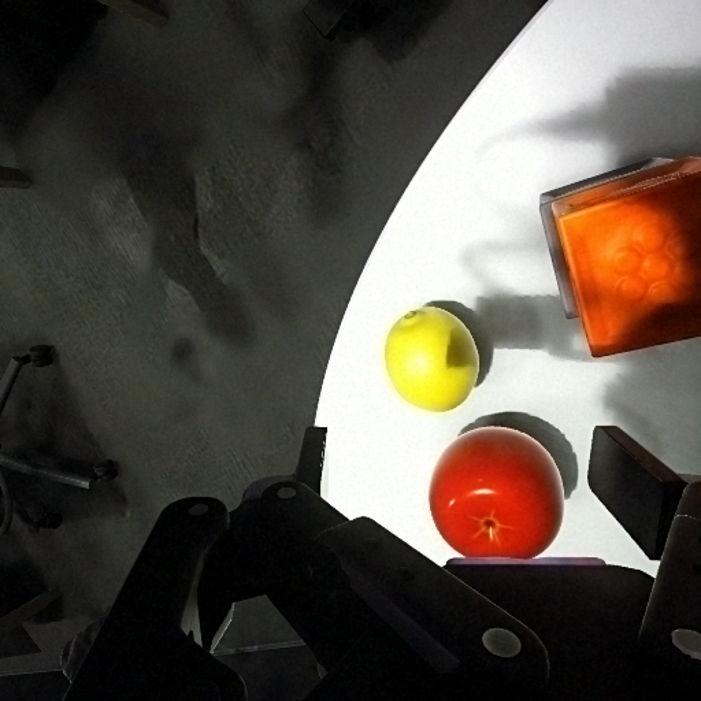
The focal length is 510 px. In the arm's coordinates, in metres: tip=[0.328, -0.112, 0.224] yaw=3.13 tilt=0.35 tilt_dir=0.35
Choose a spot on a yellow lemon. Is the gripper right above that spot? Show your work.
Yellow lemon: at (429, 375)
Where the gripper would land: (488, 311)
Gap right in the image ≈ -0.024 m
Gap up in the image ≈ -0.022 m
Image right, in the arm's axes = (cos(yaw), sin(yaw)) = (cos(3.13), sin(3.13)) = (-1.000, 0.012)
Image up, in the arm's axes = (-sin(yaw), cos(yaw)) = (-0.012, -1.000)
Move = gap right × image right + gap up × image up = -0.024 × (-1.000, 0.012) + (-0.022) × (-0.012, -1.000) = (0.024, 0.022) m
Target = tip + move = (0.328, -0.112) + (0.024, 0.022) = (0.352, -0.090) m
Length of the move = √(0.024² + 0.022²) = 0.033 m
Lined up (within 0.02 m)? 0.033 ≥ 0.02, so no
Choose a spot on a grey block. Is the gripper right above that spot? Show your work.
Grey block: at (559, 267)
Where the gripper would land: (488, 311)
Gap right in the image ≈ 0.032 m
Gap up in the image ≈ 0.039 m
Image right, in the arm's axes = (cos(yaw), sin(yaw)) = (cos(3.13), sin(3.13)) = (-1.000, 0.012)
Image up, in the arm's axes = (-sin(yaw), cos(yaw)) = (-0.012, -1.000)
Move = gap right × image right + gap up × image up = 0.032 × (-1.000, 0.012) + 0.039 × (-0.012, -1.000) = (-0.032, -0.039) m
Target = tip + move = (0.328, -0.112) + (-0.032, -0.039) = (0.296, -0.151) m
Length of the move = √((-0.032)² + (-0.039)²) = 0.050 m
Lined up (within 0.02 m)? 0.050 ≥ 0.02, so no
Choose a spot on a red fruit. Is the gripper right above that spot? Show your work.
Red fruit: at (488, 479)
Where the gripper would land: (488, 311)
Gap right in the image ≈ 0.012 m
Gap up in the image ≈ -0.072 m
Image right, in the arm's axes = (cos(yaw), sin(yaw)) = (cos(3.13), sin(3.13)) = (-1.000, 0.012)
Image up, in the arm's axes = (-sin(yaw), cos(yaw)) = (-0.012, -1.000)
Move = gap right × image right + gap up × image up = 0.012 × (-1.000, 0.012) + (-0.072) × (-0.012, -1.000) = (-0.011, 0.072) m
Target = tip + move = (0.328, -0.112) + (-0.011, 0.072) = (0.317, -0.040) m
Length of the move = √((-0.011)² + 0.072²) = 0.073 m
Lined up (within 0.02 m)? 0.073 ≥ 0.02, so no
